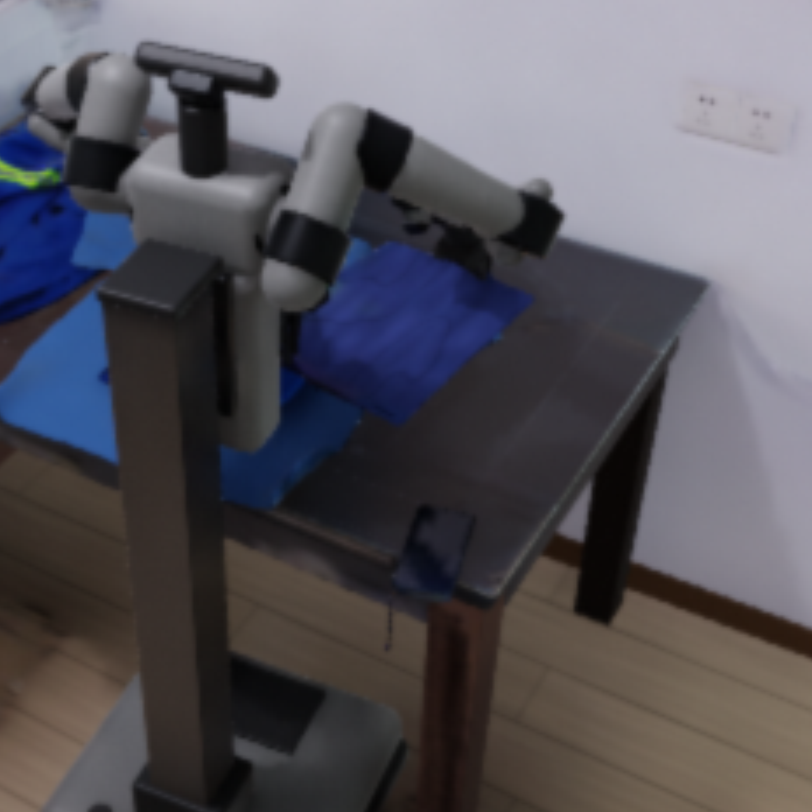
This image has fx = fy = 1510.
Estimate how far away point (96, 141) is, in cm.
188.2
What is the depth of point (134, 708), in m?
2.61
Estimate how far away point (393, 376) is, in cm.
217.9
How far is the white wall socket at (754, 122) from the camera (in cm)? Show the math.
Actual size ≈ 17.1 cm
Opposite edges: (686, 105), (794, 132)
Apparent size = √((794 − 686)² + (132 − 105)²) = 111 px
Depth = focal length × actual size / apparent size = 1510 × 17.1 / 111 = 232.6 cm
